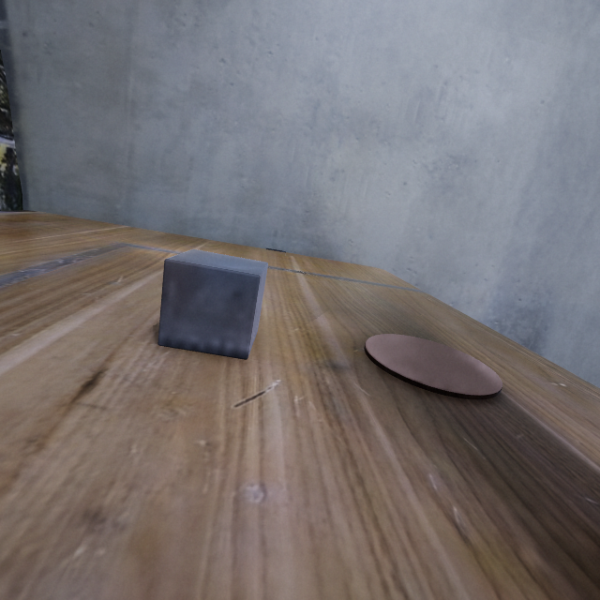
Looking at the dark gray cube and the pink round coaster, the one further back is the pink round coaster.
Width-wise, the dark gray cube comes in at 6.0 cm.
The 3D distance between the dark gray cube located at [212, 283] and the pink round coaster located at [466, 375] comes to 18.2 cm.
